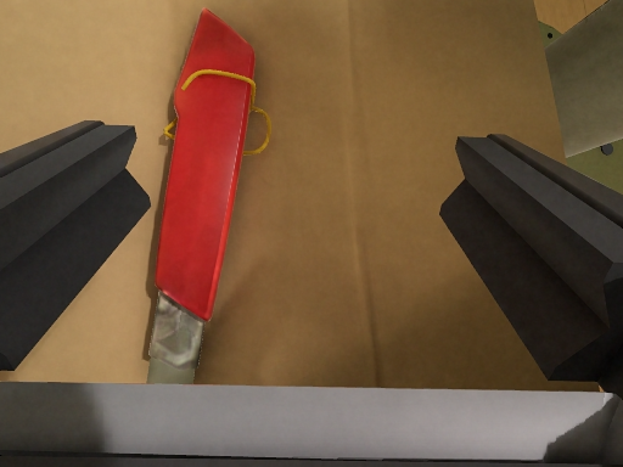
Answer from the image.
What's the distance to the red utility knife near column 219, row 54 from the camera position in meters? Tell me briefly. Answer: Looks like 0.157 m.
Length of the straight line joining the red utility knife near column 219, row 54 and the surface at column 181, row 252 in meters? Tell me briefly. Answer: Straight line: 0.086 m.
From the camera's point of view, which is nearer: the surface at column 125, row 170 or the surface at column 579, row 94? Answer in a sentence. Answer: The closer one is the surface at column 125, row 170.
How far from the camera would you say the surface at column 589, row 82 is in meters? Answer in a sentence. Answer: I'd say 0.412 m.
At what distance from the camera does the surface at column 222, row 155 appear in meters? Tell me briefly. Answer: 0.153 m from the camera.
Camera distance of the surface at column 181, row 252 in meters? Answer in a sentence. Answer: It's about 0.147 m away.
